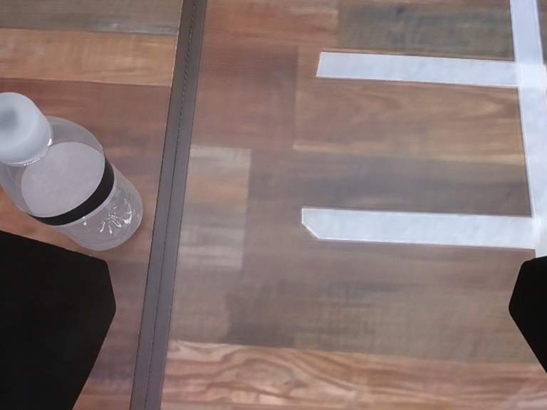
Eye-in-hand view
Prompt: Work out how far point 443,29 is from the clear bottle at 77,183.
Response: 35.1 cm

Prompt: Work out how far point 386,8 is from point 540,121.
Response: 17.1 cm

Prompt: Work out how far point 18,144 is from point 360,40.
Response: 31.6 cm

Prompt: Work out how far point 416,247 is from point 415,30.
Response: 20.5 cm

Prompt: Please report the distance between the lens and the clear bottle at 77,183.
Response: 27.4 cm

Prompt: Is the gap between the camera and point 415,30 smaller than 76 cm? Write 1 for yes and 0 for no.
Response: 1

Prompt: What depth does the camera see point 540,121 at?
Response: 41.4 cm

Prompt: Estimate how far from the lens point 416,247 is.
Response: 38.2 cm

